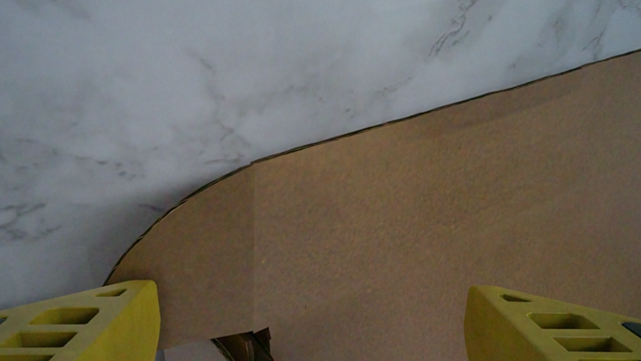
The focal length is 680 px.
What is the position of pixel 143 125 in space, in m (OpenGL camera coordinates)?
(-0.050, 0.016, -0.192)

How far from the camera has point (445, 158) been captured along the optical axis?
0.20 metres

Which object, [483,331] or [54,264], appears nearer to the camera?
[483,331]

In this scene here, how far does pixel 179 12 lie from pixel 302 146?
5.7 centimetres

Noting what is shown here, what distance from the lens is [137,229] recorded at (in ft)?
0.66

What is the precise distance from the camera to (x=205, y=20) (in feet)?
0.63

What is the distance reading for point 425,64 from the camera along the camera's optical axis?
258 mm

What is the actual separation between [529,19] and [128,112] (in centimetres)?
18.2

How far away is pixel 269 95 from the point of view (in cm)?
21.6

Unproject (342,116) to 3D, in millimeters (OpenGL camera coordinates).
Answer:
(8, 22, -240)

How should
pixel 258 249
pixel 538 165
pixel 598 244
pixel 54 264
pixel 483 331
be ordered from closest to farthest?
pixel 483 331 < pixel 258 249 < pixel 54 264 < pixel 538 165 < pixel 598 244

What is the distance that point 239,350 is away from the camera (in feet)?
0.59

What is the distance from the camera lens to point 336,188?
0.569 feet

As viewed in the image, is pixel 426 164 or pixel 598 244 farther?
pixel 598 244

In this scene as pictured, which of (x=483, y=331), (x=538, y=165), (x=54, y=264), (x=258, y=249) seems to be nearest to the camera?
(x=483, y=331)

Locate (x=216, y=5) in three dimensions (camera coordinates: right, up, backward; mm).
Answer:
(-30, 50, -193)

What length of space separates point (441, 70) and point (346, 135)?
108mm

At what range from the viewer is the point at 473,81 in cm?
28.0

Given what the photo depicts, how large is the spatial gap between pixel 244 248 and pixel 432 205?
6.6cm

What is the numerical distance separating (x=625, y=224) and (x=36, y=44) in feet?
0.80

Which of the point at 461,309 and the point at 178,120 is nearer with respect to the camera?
the point at 178,120

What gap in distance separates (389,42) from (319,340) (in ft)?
0.36

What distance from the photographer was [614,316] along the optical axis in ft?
0.43
